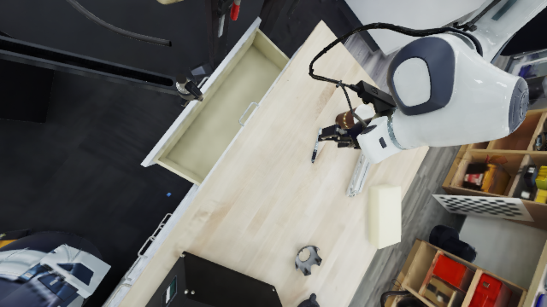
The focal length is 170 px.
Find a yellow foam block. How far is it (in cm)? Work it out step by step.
Location: (391, 208)
Edges: (384, 184), (384, 247)
Span in pixels = 247 - 184 = 63 px
True span ≈ 26.8 cm
Depth = focal length × true span / span in pixels = 170 × 26.8 / 63 = 72.3 cm
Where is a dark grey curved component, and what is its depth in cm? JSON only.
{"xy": [302, 266], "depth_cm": 62.9}
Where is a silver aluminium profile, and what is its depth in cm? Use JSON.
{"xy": [361, 164], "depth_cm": 67.3}
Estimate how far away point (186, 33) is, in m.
1.215
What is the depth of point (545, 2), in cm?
21.0
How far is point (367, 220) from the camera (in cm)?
73.8
